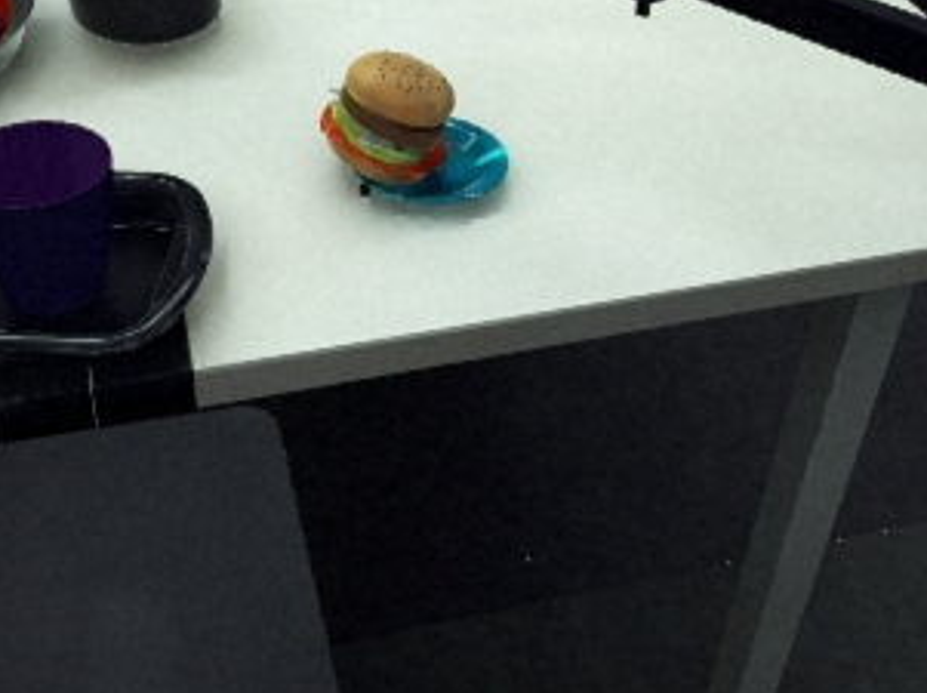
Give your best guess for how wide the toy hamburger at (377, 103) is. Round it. Approximately 7 centimetres
